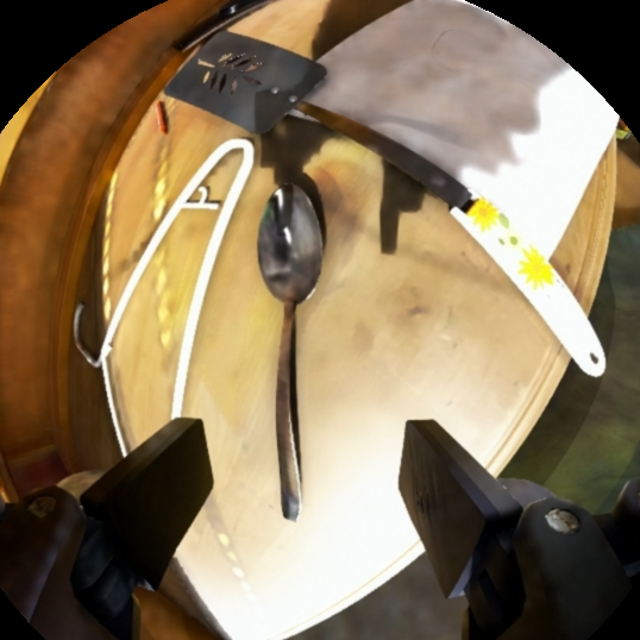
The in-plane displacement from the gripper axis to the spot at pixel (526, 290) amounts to 10.6 centimetres right and 5.1 centimetres up.
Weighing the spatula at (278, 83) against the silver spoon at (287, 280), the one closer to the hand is the silver spoon.
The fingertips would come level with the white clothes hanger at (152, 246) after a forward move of 13.2 centimetres.
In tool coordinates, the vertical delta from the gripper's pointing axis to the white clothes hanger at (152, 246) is 9.6 centimetres up.
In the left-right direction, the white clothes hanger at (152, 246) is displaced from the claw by 13.2 centimetres left.
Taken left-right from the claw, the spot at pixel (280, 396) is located 1.6 centimetres left.
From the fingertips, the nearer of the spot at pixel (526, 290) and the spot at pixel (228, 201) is the spot at pixel (526, 290).
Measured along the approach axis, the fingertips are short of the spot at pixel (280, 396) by 7.5 centimetres.
